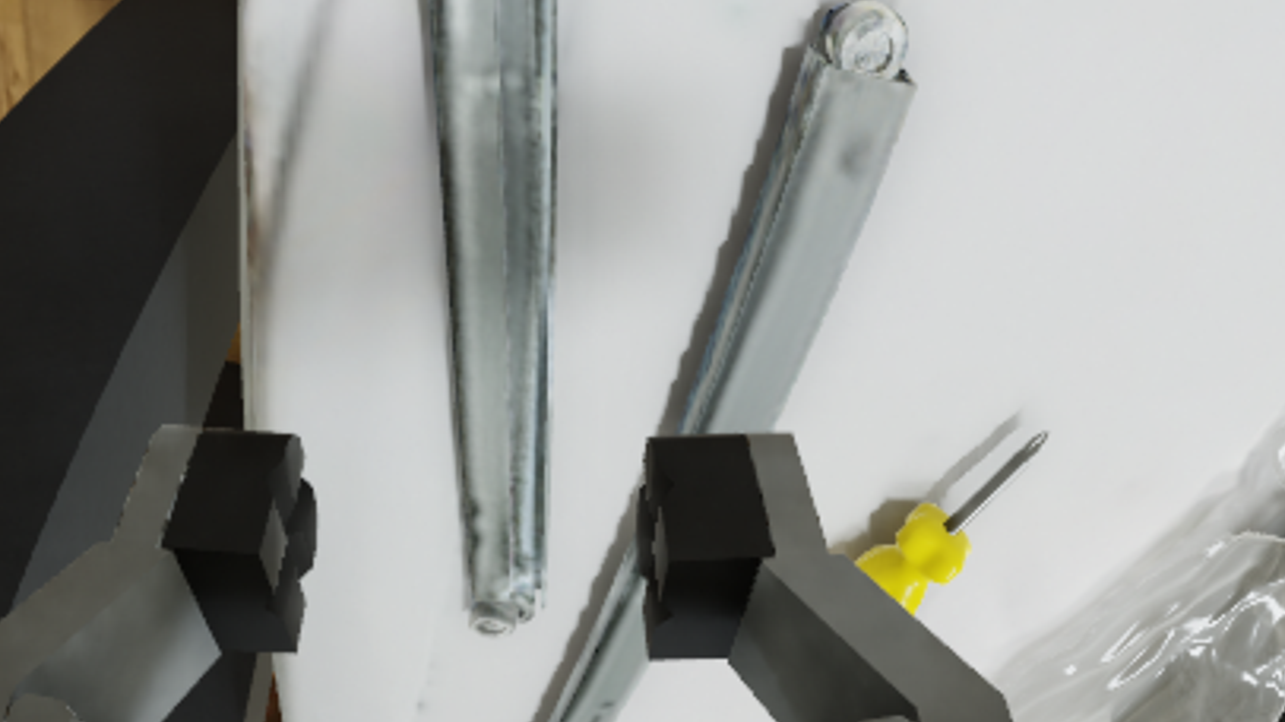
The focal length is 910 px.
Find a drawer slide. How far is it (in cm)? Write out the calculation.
Location: (742, 353)
Opposite edges: (753, 209), (854, 244)
Size in the image = sqrt((854 - 753)**2 + (244 - 209)**2) = 107 px
Real size ~ 2.1 cm
Depth = focal length * real size / size in the image = 910 * 2.1 / 107 = 17.9 cm
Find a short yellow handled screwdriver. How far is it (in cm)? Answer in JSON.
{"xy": [944, 552], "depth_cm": 21.1}
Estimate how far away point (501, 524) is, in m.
0.219
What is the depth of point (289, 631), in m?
0.081
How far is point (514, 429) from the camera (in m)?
0.205
